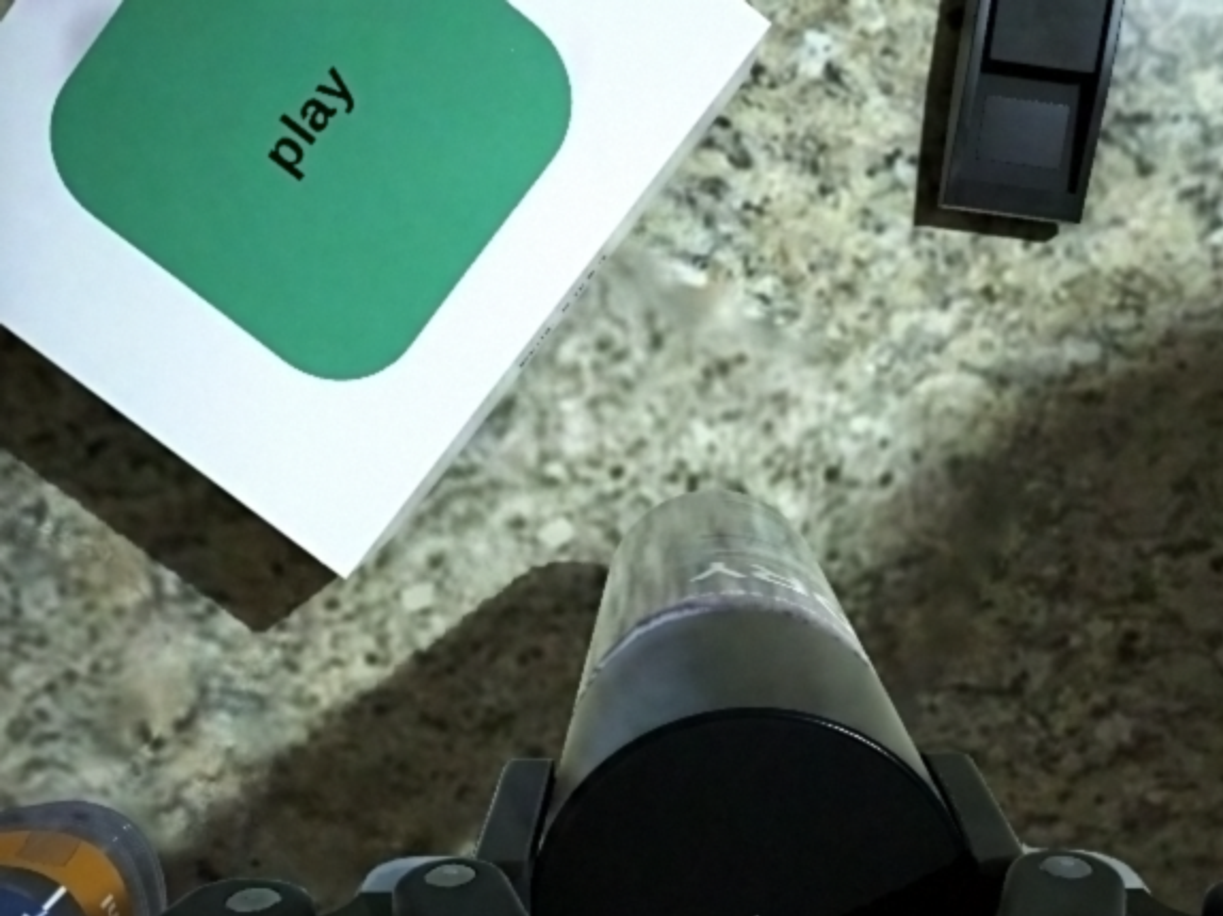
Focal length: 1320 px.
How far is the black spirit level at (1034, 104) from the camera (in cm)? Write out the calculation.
Real span ≈ 4.0 cm
Edge pixels: (952, 92), (1103, 114)
Span in the image = √((1103 - 952)² + (114 - 92)²) = 153 px
Depth = focal length × real span / span in the image = 1320 × 4.0 / 153 = 34.5 cm
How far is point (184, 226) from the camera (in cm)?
30.2
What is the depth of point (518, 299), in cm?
30.6
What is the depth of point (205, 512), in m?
0.381
